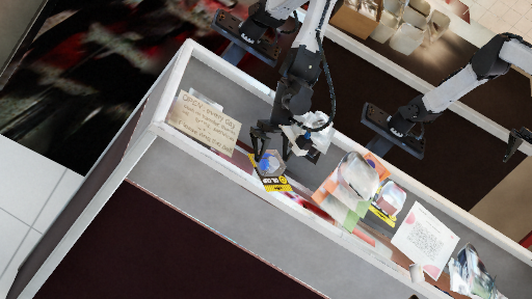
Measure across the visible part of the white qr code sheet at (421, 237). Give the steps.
Actual span ≈ 15.5 cm
Opposite edges: (403, 221), (447, 259)
Span in the image = sqrt((447 - 403)^2 + (259 - 221)^2) = 58 px
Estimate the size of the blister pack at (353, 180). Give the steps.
Actual span ≈ 11.8 cm
Opposite edges: (337, 167), (374, 196)
Span in the image = sqrt((374 - 337)^2 + (196 - 167)^2) = 47 px
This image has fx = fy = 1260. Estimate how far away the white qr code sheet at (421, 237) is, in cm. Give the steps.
Depth = focal length * actual span / span in the image = 1260 * 15.5 / 58 = 336.7 cm
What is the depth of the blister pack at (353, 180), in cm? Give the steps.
Depth = focal length * actual span / span in the image = 1260 * 11.8 / 47 = 316.3 cm
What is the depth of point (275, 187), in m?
3.142
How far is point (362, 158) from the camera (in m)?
3.244
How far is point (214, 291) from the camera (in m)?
3.368
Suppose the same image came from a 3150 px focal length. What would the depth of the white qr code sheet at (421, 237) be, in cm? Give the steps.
Depth = focal length * actual span / span in the image = 3150 * 15.5 / 58 = 841.8 cm
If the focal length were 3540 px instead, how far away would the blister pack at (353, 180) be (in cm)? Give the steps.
Depth = focal length * actual span / span in the image = 3540 * 11.8 / 47 = 888.8 cm
